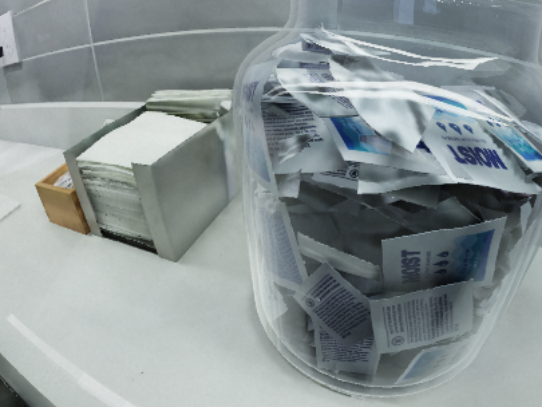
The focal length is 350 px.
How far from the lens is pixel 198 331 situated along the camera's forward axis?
28.1 centimetres

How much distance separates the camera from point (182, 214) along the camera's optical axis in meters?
0.35

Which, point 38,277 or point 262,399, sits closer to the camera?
point 262,399

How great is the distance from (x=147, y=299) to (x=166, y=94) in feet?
0.86

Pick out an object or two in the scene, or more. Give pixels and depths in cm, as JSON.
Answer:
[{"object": "metal napkin holder", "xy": [177, 214], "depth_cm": 34.1}, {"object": "napkins", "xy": [196, 106], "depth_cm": 41.0}]

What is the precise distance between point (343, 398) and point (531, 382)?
0.521 ft

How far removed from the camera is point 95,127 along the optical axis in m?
0.57

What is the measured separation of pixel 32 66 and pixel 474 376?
876 mm

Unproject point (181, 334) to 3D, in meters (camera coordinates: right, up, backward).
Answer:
(-0.078, -0.109, -0.279)

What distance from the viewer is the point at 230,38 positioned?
1.285 ft

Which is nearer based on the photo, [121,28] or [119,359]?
[119,359]

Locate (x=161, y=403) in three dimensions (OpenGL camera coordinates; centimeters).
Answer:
(-8.6, -14.6, -22.4)

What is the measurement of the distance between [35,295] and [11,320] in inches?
1.61

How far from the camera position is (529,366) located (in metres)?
0.21

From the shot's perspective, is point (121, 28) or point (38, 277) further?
point (121, 28)

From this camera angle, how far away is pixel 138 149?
13.33 inches

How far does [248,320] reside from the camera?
0.29 meters

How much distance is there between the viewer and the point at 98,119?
21.69 inches
